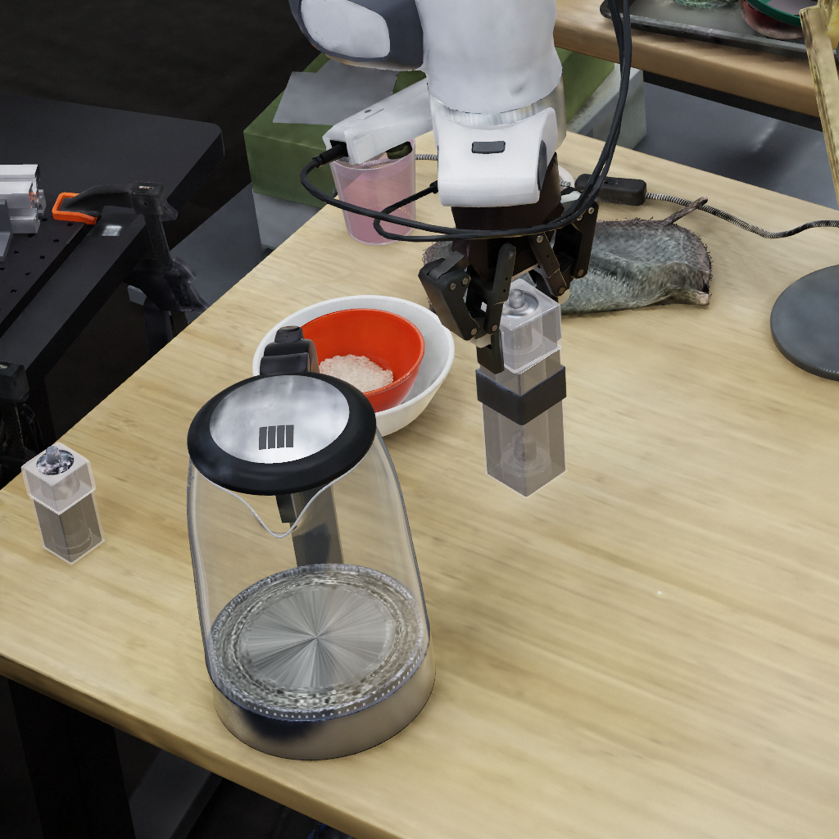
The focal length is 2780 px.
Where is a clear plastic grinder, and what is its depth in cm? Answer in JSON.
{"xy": [526, 383], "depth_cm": 193.4}
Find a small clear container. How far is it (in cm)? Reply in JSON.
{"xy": [59, 505], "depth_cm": 204.2}
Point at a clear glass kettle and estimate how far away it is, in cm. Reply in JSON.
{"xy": [310, 544], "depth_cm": 178.8}
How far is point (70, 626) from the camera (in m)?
2.027
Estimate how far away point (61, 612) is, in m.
2.040
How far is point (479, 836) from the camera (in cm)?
182.9
